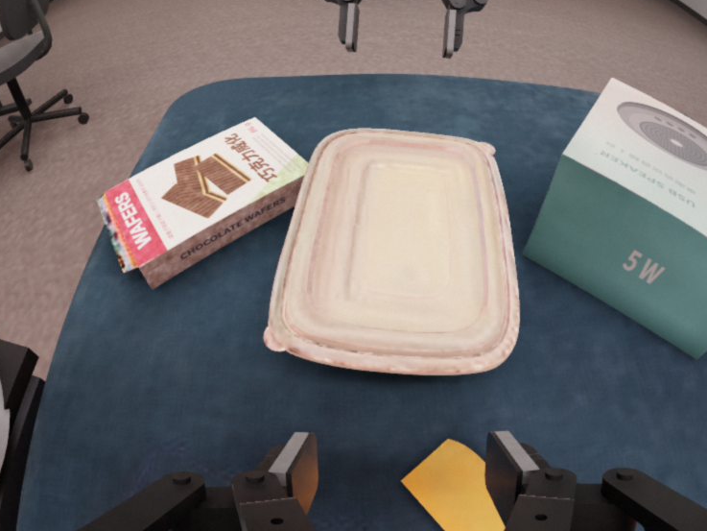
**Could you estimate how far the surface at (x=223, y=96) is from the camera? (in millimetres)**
Roughly 457 mm.

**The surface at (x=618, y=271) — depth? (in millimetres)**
Roughly 252 mm.

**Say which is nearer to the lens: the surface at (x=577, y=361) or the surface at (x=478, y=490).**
The surface at (x=478, y=490).

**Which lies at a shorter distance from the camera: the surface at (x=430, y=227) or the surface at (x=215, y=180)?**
The surface at (x=430, y=227).

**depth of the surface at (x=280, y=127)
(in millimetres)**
Roughly 411 mm.

